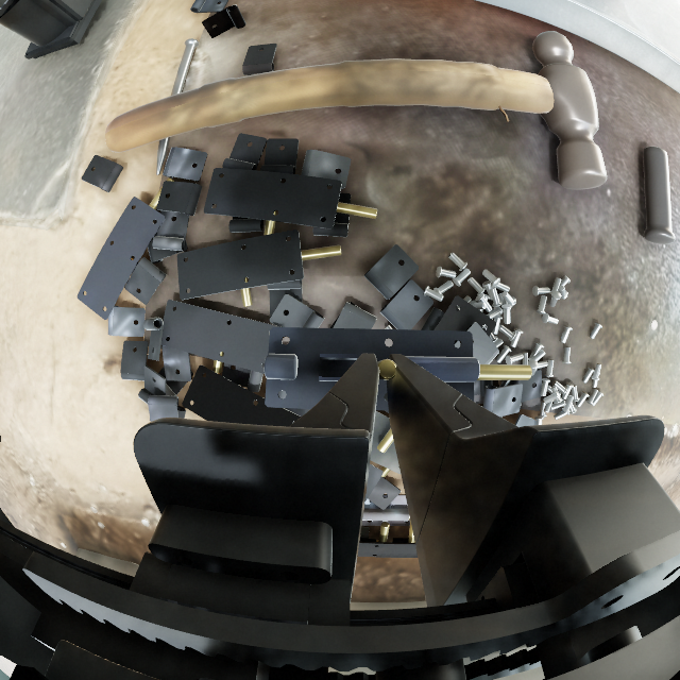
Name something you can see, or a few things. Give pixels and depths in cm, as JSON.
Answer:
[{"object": "rectangular metal plate", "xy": [106, 287], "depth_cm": 18.3}, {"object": "hinge keeper", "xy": [146, 271], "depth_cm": 18.8}, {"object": "wooden handled hammer", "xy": [353, 81], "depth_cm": 14.7}, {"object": "black barrel bolt", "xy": [216, 275], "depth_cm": 18.7}]

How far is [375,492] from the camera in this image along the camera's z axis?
21.1 centimetres

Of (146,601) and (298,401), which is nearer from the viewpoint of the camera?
(146,601)

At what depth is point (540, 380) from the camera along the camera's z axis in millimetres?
200

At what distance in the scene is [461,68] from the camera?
141mm

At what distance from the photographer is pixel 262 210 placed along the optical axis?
178 millimetres

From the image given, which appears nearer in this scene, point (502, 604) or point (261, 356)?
point (502, 604)

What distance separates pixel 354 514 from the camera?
40 millimetres

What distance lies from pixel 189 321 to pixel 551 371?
227 mm

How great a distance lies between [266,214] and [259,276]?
0.114 ft

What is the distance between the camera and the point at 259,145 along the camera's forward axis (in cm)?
18.1

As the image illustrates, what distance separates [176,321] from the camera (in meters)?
0.194

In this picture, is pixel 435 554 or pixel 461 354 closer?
pixel 435 554

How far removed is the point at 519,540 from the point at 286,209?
17.8 centimetres

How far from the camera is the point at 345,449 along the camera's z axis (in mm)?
35

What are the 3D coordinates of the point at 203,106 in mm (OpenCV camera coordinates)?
(-75, -128, 152)

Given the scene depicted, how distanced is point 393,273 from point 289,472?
16.3 cm

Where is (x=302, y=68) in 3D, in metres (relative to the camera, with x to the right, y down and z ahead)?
(-0.020, -0.146, 0.148)
